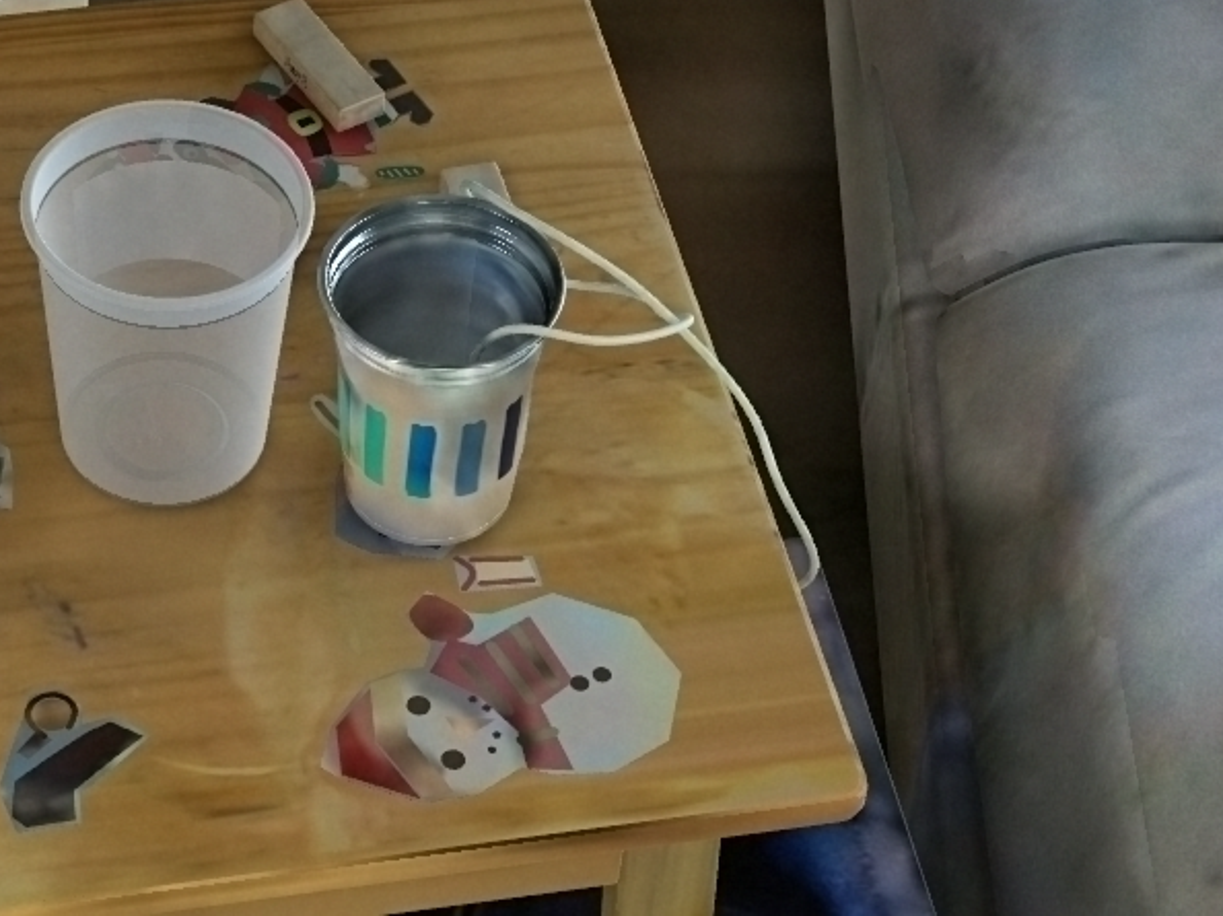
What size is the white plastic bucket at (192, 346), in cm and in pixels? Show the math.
Physical span ≈ 16.6 cm
Opposite edges: (104, 491), (190, 101)
Span in the image = √((190 − 104)² + (491 − 101)²) = 399 px
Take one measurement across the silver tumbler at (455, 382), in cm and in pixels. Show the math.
Physical span ≈ 14.3 cm
Opposite edges: (429, 193), (476, 534)
Span in the image = √((476 − 429)² + (534 − 193)²) = 344 px
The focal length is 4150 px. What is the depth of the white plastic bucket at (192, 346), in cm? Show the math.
Depth = focal length × physical span ÷ span in the image = 4150 × 16.6 ÷ 399 = 172.7 cm
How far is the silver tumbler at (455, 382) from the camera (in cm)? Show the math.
Depth = focal length × physical span ÷ span in the image = 4150 × 14.3 ÷ 344 = 172.5 cm
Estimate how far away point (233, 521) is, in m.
1.713
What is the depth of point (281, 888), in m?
1.594
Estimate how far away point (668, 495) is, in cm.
172.8
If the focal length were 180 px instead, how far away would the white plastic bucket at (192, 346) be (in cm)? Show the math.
Depth = focal length × physical span ÷ span in the image = 180 × 16.6 ÷ 399 = 7.5 cm
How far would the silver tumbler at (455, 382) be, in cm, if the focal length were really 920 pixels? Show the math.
Depth = focal length × physical span ÷ span in the image = 920 × 14.3 ÷ 344 = 38.2 cm
